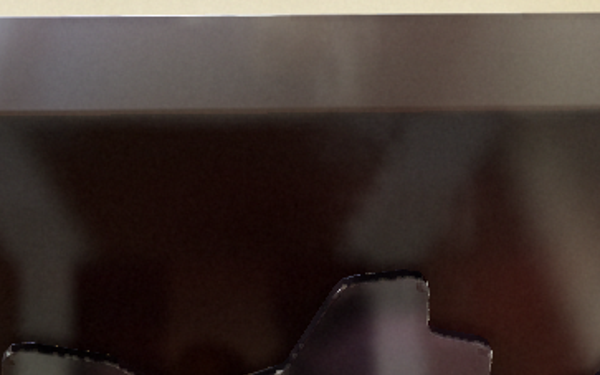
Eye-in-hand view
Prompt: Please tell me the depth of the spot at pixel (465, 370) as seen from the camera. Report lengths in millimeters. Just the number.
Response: 82

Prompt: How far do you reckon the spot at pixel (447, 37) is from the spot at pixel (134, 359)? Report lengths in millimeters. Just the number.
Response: 38

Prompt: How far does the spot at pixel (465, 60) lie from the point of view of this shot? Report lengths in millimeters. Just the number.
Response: 66

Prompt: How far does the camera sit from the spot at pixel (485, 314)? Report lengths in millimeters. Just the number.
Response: 78

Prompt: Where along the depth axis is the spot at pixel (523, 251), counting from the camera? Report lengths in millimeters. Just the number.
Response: 73

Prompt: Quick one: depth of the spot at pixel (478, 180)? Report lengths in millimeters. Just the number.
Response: 67

